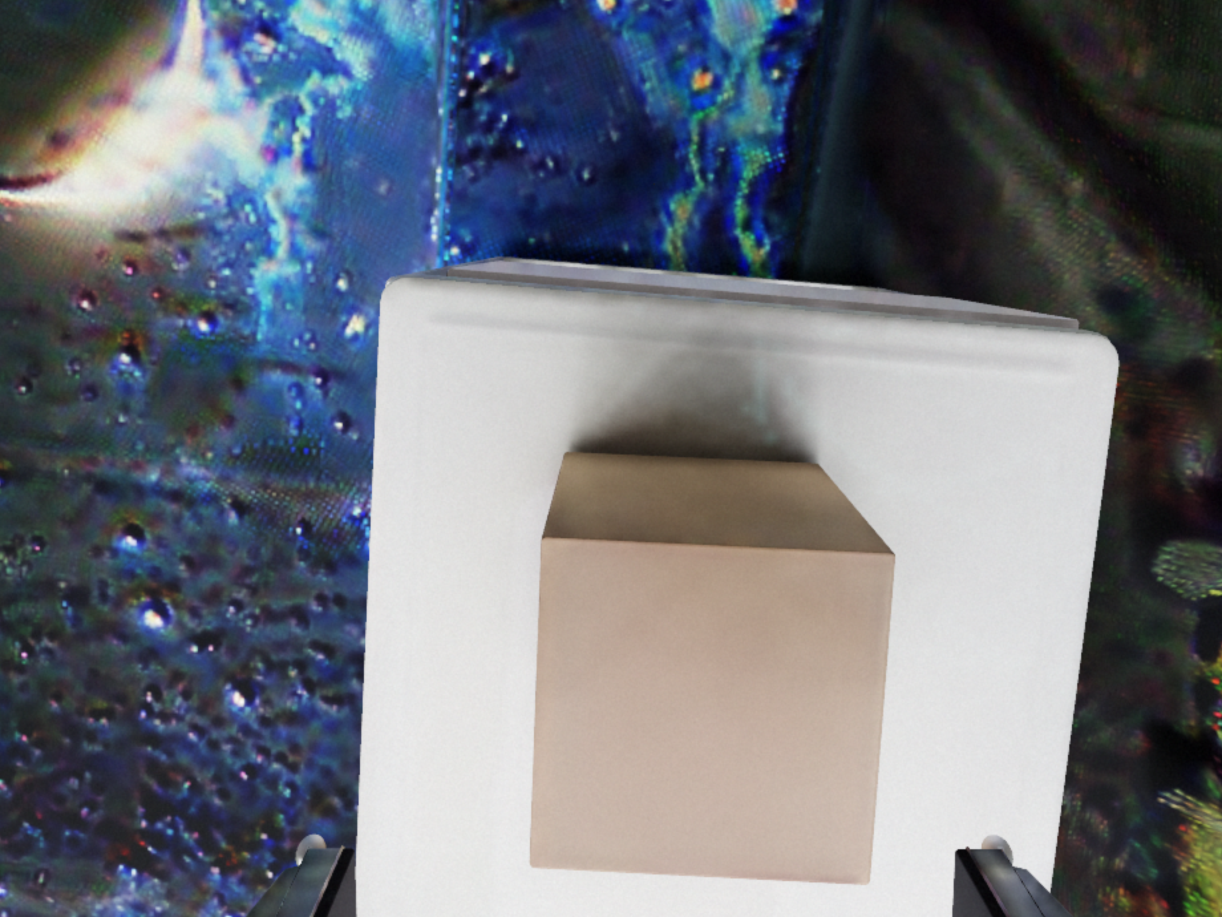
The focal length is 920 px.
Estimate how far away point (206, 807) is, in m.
0.434
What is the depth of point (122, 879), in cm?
43.8
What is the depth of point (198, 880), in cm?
43.8
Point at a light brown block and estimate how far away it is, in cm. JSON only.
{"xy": [779, 666], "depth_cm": 15.3}
